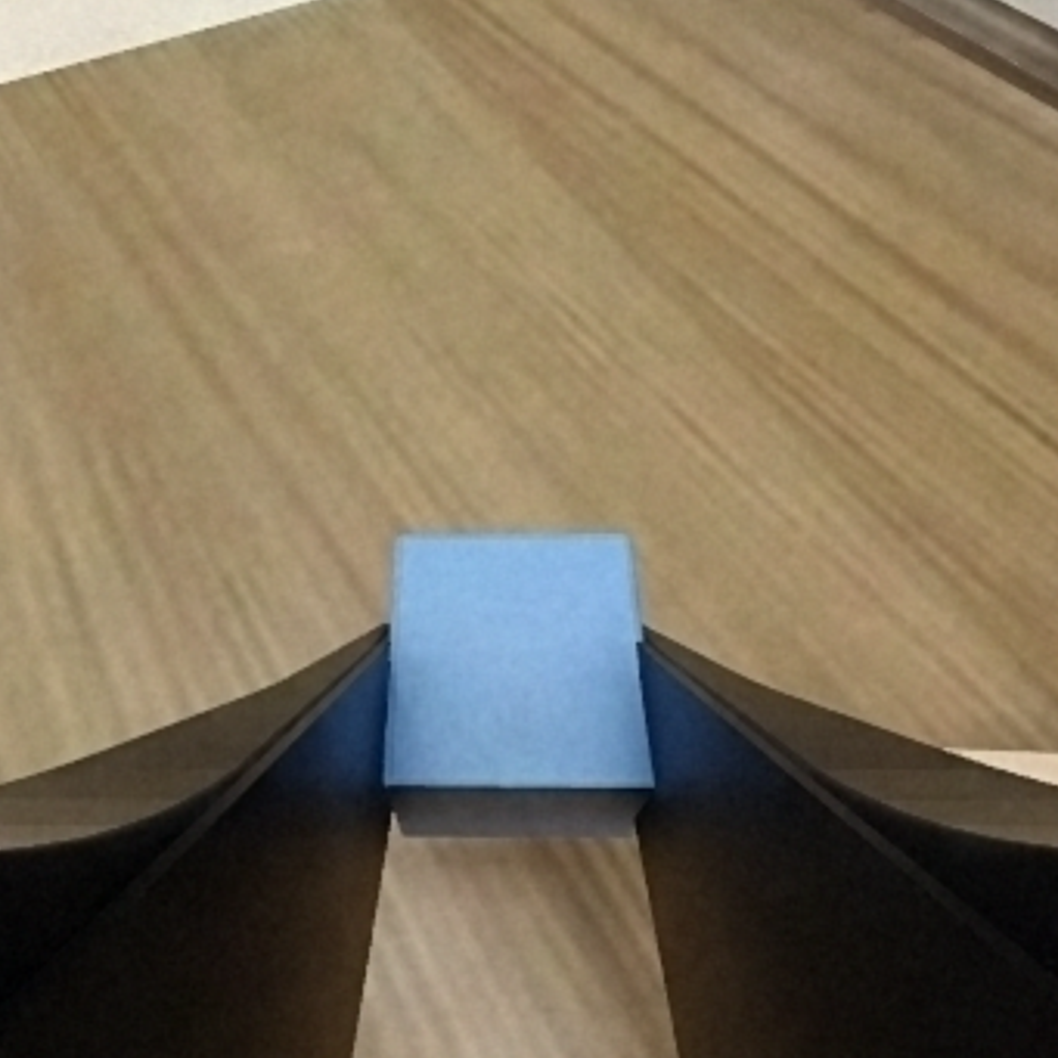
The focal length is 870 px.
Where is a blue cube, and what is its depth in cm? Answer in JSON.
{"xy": [535, 699], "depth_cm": 9.6}
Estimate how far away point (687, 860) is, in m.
0.078
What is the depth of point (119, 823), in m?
0.038
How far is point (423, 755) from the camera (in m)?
0.092
